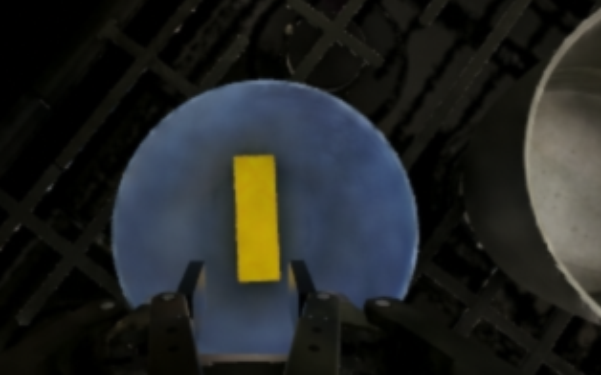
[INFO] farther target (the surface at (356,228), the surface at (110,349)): surface at (356,228)
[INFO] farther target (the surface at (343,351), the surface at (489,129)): surface at (489,129)
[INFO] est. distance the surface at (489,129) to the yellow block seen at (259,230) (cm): 15.4
